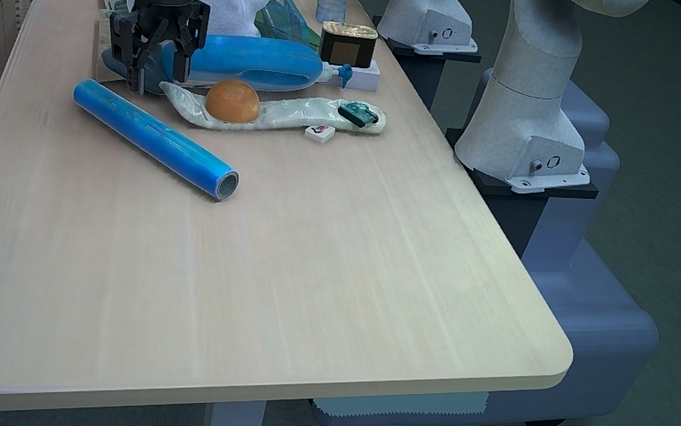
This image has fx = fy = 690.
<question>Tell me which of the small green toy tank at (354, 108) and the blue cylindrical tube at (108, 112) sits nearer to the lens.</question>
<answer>The blue cylindrical tube.</answer>
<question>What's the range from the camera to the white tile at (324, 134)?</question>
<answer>106.5 centimetres.</answer>
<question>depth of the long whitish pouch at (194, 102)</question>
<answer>103.4 centimetres.</answer>
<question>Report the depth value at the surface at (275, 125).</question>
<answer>105.8 centimetres.</answer>
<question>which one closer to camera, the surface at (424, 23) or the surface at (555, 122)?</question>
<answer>The surface at (555, 122).</answer>
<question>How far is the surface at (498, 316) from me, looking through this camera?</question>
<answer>81.8 centimetres.</answer>
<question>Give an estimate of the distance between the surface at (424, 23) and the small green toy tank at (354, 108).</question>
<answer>42.3 centimetres.</answer>
